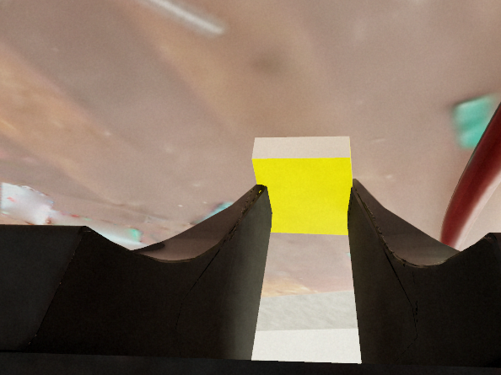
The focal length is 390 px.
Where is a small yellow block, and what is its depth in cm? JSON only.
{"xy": [304, 183], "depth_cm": 13.4}
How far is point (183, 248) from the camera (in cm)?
7.8
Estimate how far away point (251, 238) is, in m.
0.113
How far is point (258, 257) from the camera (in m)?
0.125
